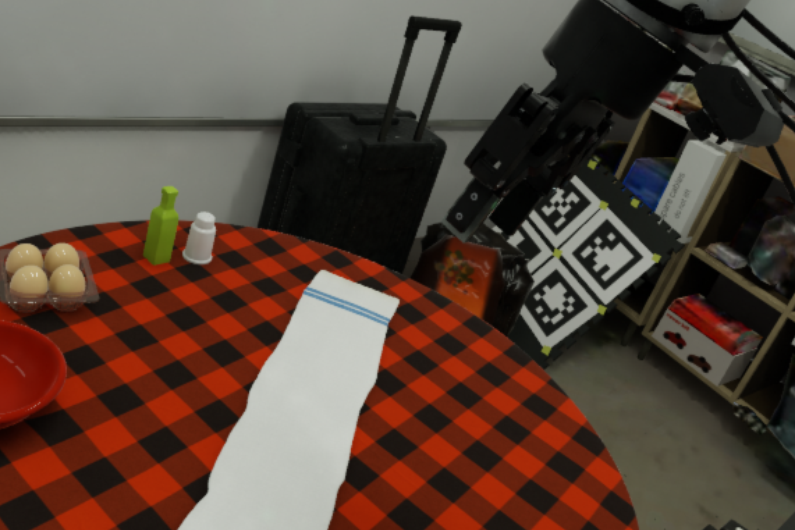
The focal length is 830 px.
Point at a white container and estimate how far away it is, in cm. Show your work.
Pixel: (198, 249)
Edge pixels: (195, 264), (204, 211)
Size in pixels = sqrt((204 - 195)^2 + (264 - 211)^2) = 54 px
Physical size: about 8.0 cm
Depth = focal length * physical size / size in pixels = 830 * 8.0 / 54 = 123.0 cm
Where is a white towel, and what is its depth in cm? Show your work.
Pixel: (288, 500)
Edge pixels: (229, 434), (336, 491)
Size in pixels = sqrt((336 - 229)^2 + (491 - 434)^2) = 121 px
Physical size: about 13.7 cm
Depth = focal length * physical size / size in pixels = 830 * 13.7 / 121 = 94.0 cm
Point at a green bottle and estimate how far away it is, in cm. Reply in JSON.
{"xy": [159, 217], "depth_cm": 116.4}
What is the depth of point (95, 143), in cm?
203.0
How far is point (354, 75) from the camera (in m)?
2.391
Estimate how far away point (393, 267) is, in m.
2.473
